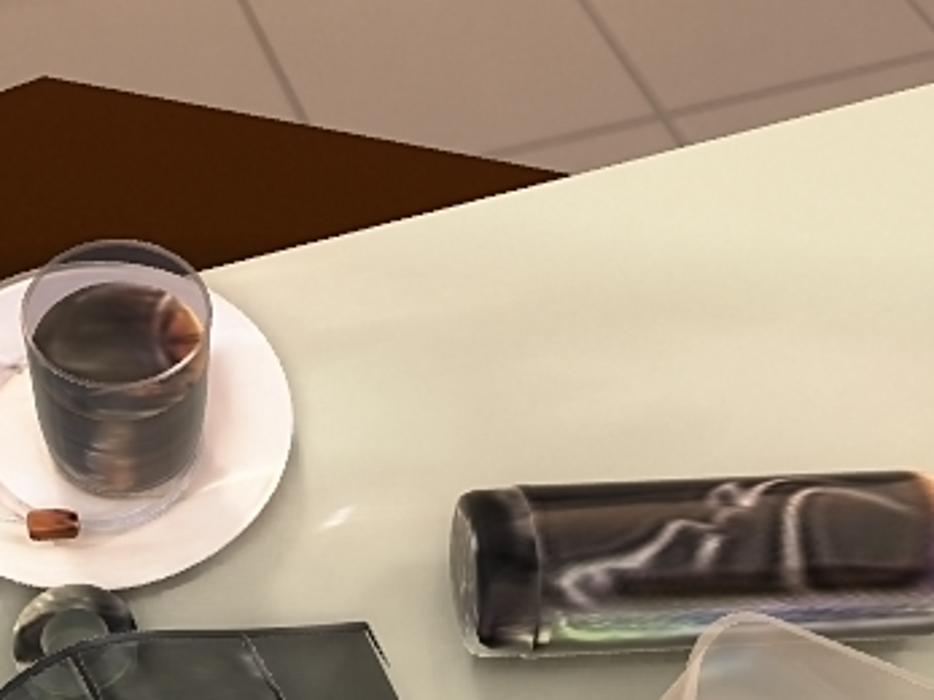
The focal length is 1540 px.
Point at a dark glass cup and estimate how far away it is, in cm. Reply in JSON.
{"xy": [125, 378], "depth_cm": 68.0}
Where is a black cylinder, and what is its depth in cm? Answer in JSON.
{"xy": [744, 529], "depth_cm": 64.5}
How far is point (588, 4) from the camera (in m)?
2.12
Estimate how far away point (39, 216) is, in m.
1.19
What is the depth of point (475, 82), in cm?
201.3
